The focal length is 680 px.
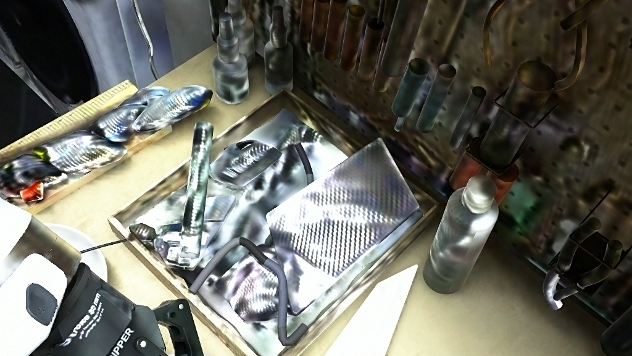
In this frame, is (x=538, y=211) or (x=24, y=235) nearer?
(x=24, y=235)

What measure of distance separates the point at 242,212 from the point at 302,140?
4.80 inches

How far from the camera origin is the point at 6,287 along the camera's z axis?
45.2 cm

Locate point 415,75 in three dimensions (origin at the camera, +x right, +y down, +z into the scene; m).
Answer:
(0.098, -0.102, 0.676)

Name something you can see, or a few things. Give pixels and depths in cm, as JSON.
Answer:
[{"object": "silver textured rectangle", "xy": [359, 218], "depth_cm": 72.2}, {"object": "gray bottle", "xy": [462, 235], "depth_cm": 63.5}, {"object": "dark grey bent rod", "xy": [194, 290], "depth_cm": 67.9}]

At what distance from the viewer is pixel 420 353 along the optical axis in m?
0.702

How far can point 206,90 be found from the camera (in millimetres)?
820

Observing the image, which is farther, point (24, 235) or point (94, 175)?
point (94, 175)

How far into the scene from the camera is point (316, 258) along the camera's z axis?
702mm

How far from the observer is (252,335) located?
2.244 feet

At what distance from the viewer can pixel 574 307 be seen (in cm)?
73.8

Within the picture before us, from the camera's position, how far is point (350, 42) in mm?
732

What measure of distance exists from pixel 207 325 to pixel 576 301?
16.82 inches

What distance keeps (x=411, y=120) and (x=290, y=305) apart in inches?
9.89

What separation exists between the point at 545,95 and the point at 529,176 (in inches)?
5.25

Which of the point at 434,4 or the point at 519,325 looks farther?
the point at 519,325

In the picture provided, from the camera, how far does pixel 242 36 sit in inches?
33.81

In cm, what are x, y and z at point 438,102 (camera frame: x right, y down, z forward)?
(12.3, -7.5, 68.3)
